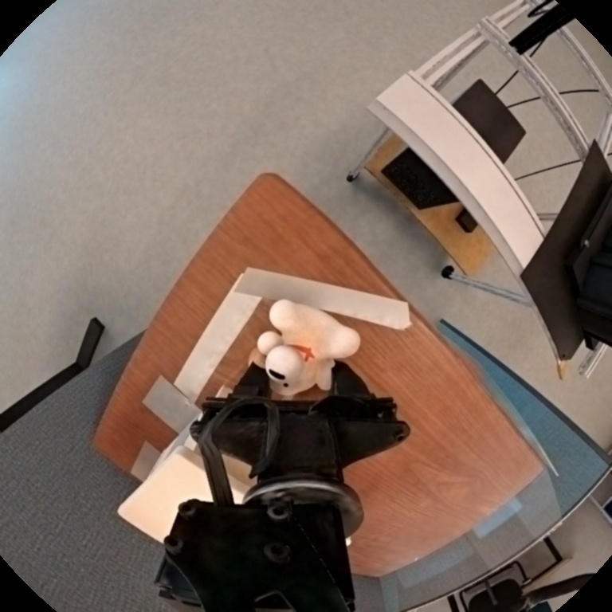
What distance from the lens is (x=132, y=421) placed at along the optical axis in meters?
0.242

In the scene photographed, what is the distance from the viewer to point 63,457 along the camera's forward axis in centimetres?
21.0

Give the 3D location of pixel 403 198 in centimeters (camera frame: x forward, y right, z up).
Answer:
(70.0, 27.8, 30.5)

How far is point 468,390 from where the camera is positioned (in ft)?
0.762

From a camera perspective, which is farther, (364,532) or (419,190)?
(419,190)

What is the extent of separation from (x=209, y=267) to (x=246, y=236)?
3.9cm

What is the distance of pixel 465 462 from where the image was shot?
0.260 m

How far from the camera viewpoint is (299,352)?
5.82 inches

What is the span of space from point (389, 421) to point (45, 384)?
1349 millimetres

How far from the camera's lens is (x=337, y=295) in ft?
0.684

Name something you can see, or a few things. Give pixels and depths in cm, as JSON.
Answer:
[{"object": "puppy doll", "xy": [295, 354], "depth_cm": 14.3}]

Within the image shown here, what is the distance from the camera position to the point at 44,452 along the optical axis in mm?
190

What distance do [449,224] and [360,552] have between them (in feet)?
2.760

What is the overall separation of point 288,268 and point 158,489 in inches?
7.47

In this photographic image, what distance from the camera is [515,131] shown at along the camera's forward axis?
1.223 ft

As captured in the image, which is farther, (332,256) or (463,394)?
(463,394)

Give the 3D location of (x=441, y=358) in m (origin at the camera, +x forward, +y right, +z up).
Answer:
(0.223, 0.123, -0.048)

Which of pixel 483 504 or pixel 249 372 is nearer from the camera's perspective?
pixel 249 372
